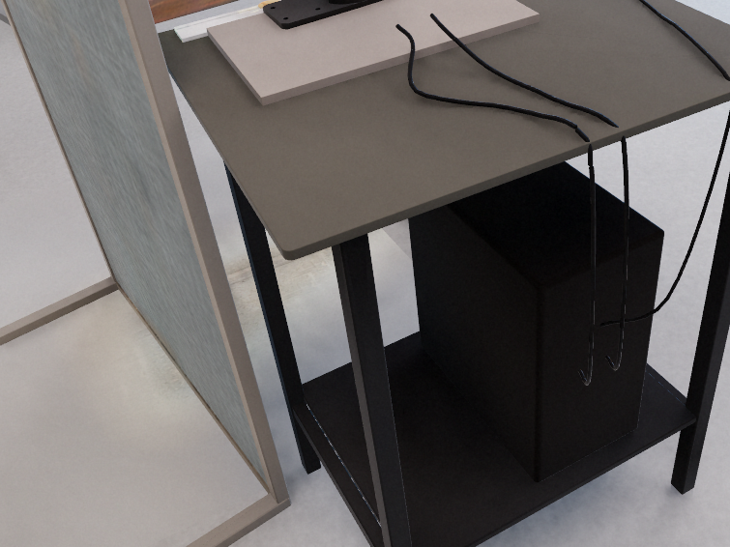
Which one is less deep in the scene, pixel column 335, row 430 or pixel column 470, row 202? pixel column 470, row 202
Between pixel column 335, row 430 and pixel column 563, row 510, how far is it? approx. 365 mm
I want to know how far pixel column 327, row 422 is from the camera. approx. 1181 mm
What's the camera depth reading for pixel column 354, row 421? approx. 1176 mm
